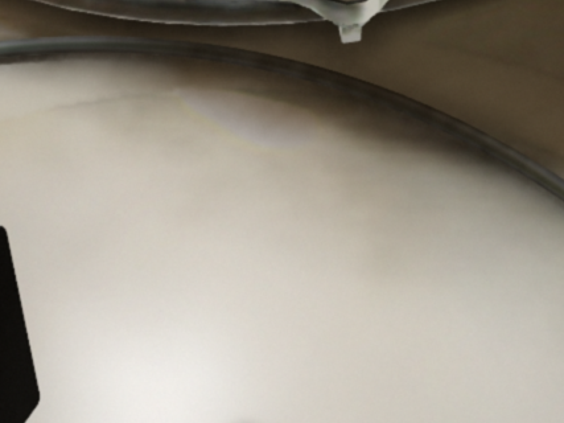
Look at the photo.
**Work out whether the point at (19, 353) or the point at (359, 20) is the more distant one.
A: the point at (359, 20)
B: the point at (19, 353)**
A

**i need the depth for the point at (44, 377)
A: 7.7cm
B: 14.5cm
C: 27.3cm**
B

**How far is the point at (517, 397) from me, looking through this camera?
A: 63.6cm
B: 13.4cm
C: 22.5cm
D: 37.8cm**
B

**Report the depth value at the point at (548, 17).
A: 17.7cm
B: 12.4cm**
A

**For this image, is the camera closer to the point at (192, 213) or not, when compared with the point at (9, 57)?
A: Yes
B: No**
A

